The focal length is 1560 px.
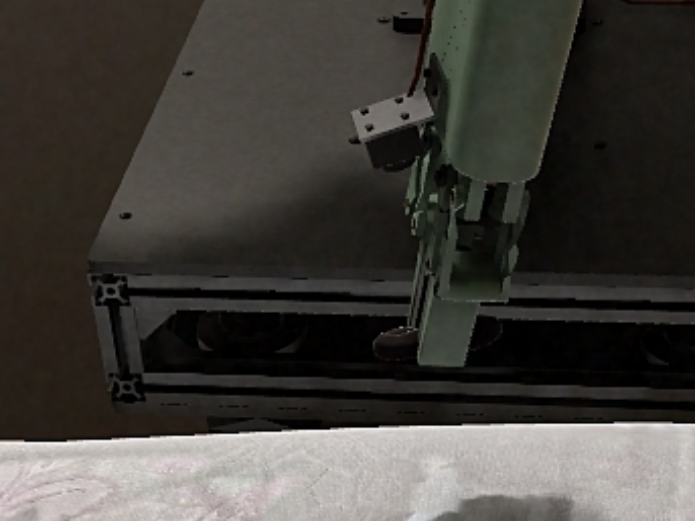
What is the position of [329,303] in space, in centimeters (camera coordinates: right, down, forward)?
(-1.3, 3.0, 109.1)

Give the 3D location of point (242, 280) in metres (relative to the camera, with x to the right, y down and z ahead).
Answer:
(-0.073, 0.014, 1.090)

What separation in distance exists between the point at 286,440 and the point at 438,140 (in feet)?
0.687

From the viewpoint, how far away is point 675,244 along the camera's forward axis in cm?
107.8

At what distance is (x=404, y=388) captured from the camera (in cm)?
112.5

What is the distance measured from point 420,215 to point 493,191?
0.059m

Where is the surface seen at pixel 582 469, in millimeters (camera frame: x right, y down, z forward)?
(120, 107, 794)

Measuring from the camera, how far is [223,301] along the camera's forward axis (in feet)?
3.613

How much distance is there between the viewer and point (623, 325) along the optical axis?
1.215 meters

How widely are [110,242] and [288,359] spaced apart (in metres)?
0.155

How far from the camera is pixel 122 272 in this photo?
43.22 inches

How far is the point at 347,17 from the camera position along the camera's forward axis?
1411mm

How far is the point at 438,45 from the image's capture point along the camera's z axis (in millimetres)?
689

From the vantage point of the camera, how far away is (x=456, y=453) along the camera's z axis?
81.0 cm

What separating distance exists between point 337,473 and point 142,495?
0.327 feet

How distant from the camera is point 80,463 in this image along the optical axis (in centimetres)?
82.8
